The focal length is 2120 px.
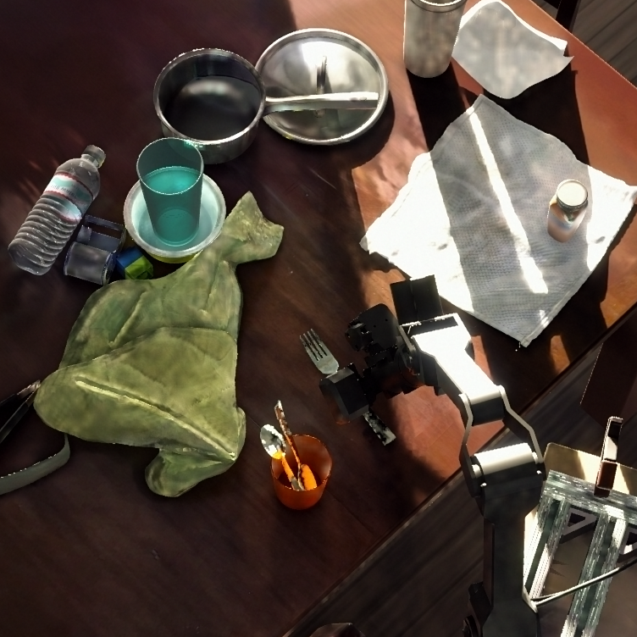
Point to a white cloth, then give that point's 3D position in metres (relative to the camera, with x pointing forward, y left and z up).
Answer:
(509, 59), at (2.987, -0.269, 0.364)

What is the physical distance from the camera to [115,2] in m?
3.052

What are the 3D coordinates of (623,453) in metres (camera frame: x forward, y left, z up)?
(3.586, -0.515, -0.228)

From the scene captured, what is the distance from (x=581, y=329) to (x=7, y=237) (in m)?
0.785

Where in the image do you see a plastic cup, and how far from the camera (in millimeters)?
(175, 191), 2862 millimeters

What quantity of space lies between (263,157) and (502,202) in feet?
1.105

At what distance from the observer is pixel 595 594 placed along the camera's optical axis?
2.626m

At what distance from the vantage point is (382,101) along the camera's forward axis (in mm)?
2986

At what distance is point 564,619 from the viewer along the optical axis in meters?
2.650

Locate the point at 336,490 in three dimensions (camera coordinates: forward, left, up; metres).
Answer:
(2.729, -0.023, -0.222)

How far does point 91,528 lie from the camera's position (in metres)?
2.693

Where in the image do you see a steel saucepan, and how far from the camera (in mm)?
[202, 102], 2979 mm

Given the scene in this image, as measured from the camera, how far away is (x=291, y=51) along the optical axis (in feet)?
9.908

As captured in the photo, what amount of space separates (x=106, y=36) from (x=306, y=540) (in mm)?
810

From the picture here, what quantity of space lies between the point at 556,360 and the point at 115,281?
23.48 inches

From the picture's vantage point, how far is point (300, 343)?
282.1cm

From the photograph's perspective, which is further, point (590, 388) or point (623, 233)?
point (590, 388)

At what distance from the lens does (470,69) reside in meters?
3.011

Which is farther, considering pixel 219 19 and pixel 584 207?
pixel 219 19

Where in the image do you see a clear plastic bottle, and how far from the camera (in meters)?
(46, 219), 2.817 meters

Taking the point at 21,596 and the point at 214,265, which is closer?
the point at 21,596

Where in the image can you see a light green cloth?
(136, 351)
